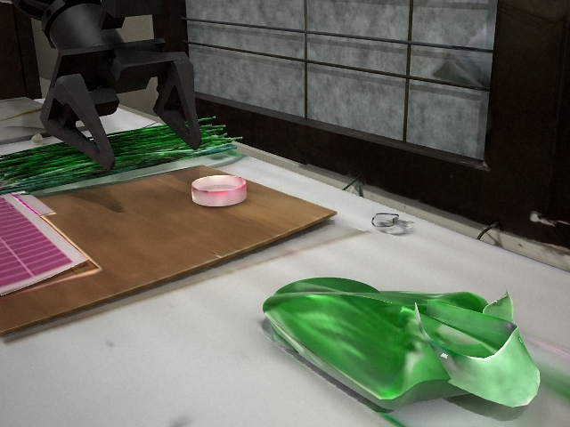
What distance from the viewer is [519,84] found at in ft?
3.583

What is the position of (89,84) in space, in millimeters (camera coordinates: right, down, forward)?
(-178, -117, 605)

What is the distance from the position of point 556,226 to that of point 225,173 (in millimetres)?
643

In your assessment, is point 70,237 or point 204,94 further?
point 204,94

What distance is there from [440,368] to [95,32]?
423 millimetres

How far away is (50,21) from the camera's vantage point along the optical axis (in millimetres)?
601

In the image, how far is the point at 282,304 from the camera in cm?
40.1

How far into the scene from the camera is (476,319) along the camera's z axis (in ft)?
1.256

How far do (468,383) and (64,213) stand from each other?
1.348ft

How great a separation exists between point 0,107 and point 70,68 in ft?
1.956

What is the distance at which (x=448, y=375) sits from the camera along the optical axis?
0.343m

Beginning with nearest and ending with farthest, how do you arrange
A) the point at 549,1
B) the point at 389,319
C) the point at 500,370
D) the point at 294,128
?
the point at 500,370 < the point at 389,319 < the point at 549,1 < the point at 294,128

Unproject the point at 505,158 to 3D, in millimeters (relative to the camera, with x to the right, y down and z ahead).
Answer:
(380, -94, 1147)

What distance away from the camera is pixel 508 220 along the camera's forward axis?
117.0 cm

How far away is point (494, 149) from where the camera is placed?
1.159 meters

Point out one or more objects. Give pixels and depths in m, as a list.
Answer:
- pink grid sheet [23, 195]: 0.657 m
- brown board [144, 228]: 0.574 m
- shallow round container [201, 193]: 0.615 m

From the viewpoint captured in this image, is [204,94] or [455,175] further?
[204,94]

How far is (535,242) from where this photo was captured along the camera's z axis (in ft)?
3.733
